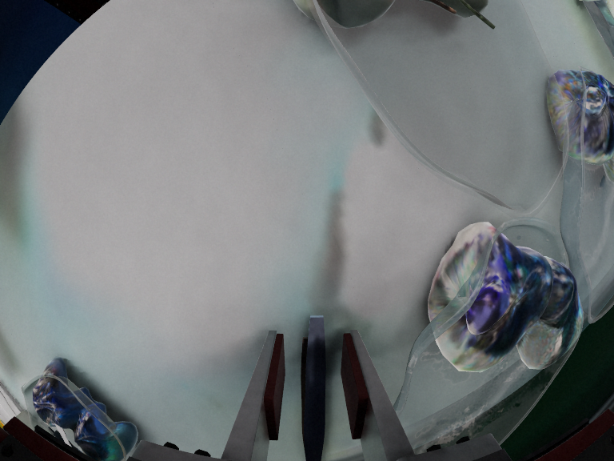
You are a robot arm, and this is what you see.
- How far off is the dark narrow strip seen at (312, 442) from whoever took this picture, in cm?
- Depth: 12.8 cm.
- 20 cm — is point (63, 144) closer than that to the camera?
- yes
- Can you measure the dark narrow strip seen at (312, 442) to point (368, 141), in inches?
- Straight line: 6.7 in.
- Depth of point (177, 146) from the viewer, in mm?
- 107 mm, roughly.
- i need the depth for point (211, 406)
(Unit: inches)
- About 5.1 in from the camera.
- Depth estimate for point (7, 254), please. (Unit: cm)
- I'd say 11.5 cm.
